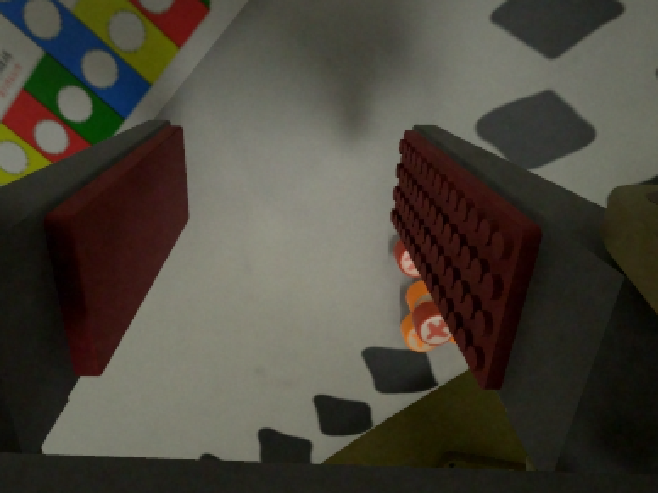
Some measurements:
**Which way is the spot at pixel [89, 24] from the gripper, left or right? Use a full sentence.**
To line up with the spot at pixel [89, 24], the gripper must shift left.

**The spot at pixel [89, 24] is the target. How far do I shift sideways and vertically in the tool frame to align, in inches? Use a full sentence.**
The gripper should go 2.2 in to the left and 1.2 in up.

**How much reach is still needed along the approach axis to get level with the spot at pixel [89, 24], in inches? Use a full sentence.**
The approach depth from the fingertips to the spot at pixel [89, 24] is about 1.6 in.

